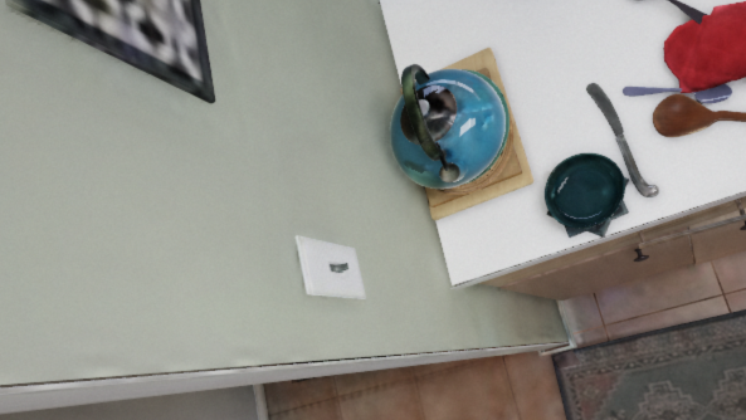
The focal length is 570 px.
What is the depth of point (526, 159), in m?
1.013
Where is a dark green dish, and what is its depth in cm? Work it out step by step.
Pixel: (571, 184)
Edge pixels: (545, 190), (625, 190)
Apparent size = 625 - 545 = 80 px
True size ≈ 12.8 cm
Depth = focal length · true size / apparent size = 570 · 12.8 / 80 = 91.2 cm
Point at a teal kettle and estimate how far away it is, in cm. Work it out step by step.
Pixel: (435, 161)
Edge pixels: (432, 188), (461, 69)
Apparent size = √((461 - 432)² + (188 - 69)²) = 122 px
True size ≈ 20.5 cm
Depth = focal length · true size / apparent size = 570 · 20.5 / 122 = 95.8 cm
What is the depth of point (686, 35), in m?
0.915
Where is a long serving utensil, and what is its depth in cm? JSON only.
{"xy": [601, 105], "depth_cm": 97.4}
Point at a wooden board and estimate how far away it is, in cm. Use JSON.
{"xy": [513, 182], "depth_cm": 101.6}
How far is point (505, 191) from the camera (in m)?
1.021
